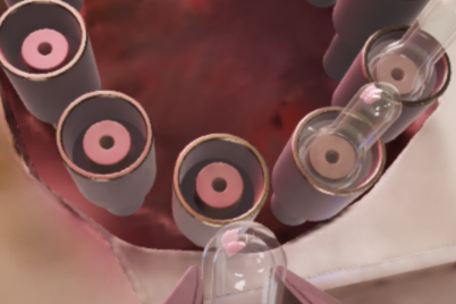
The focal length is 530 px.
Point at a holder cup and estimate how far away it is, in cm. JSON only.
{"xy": [107, 157], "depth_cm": 21.8}
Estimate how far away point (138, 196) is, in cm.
24.3
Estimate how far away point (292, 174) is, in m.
0.22
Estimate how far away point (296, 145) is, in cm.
21.5
